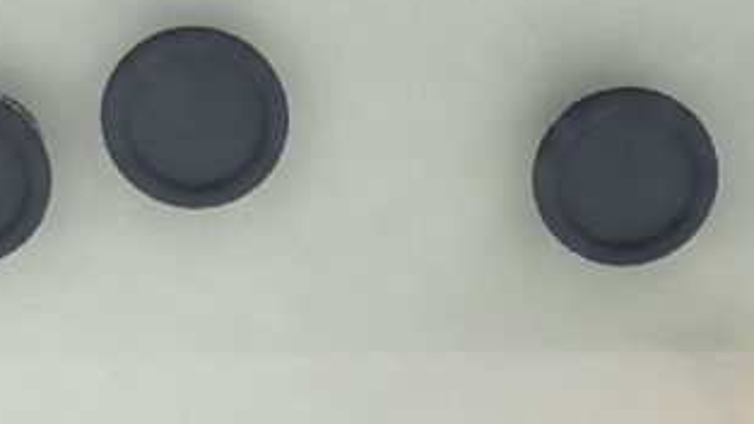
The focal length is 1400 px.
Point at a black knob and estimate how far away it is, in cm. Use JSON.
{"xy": [588, 181], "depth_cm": 18.6}
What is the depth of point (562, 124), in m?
0.183
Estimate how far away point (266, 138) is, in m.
0.183
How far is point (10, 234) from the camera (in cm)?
18.6
